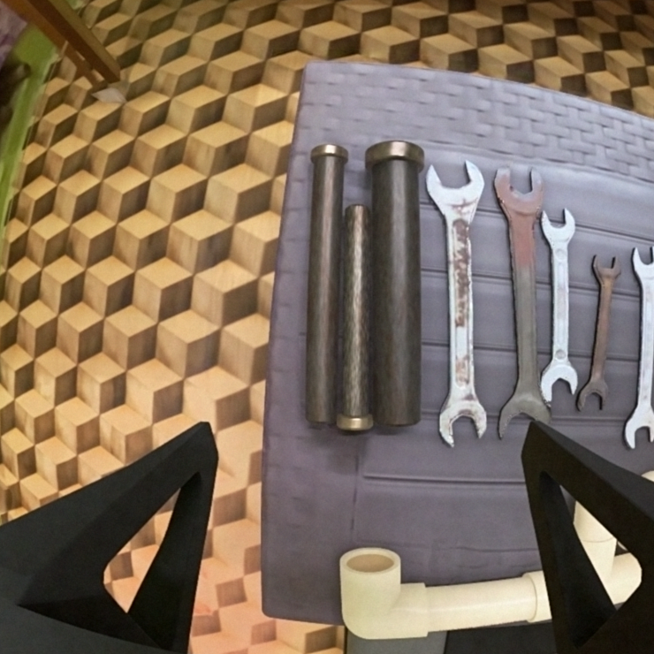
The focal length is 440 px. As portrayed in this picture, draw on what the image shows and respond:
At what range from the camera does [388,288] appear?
0.249 meters

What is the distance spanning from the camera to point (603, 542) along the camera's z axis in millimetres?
224

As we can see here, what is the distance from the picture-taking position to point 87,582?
0.057 metres

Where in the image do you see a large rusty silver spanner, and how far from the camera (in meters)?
(459,210), 0.273 meters

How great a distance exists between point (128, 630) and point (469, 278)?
0.261 m

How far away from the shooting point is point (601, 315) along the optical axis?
0.261m

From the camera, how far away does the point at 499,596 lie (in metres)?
0.235

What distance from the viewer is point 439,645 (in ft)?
1.586

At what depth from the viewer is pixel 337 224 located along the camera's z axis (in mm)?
266

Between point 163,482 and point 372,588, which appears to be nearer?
point 163,482

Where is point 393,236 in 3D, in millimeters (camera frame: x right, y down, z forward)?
(38, -53, 249)

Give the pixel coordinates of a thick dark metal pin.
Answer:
[397, 184]

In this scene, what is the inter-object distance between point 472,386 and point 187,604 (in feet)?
0.728

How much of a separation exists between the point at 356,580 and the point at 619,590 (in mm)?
193

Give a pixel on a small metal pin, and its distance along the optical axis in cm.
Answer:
(353,258), 26.6 cm

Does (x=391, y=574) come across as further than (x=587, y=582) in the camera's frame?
Yes

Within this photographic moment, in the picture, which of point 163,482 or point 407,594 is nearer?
point 163,482

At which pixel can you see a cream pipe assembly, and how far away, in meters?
(477, 604), 0.234 meters

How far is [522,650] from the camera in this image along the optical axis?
46.4 centimetres

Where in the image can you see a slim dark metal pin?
(315, 378)

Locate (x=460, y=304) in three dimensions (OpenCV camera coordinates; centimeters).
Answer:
(8.5, -1.5, 27.1)

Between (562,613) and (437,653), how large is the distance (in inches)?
22.55
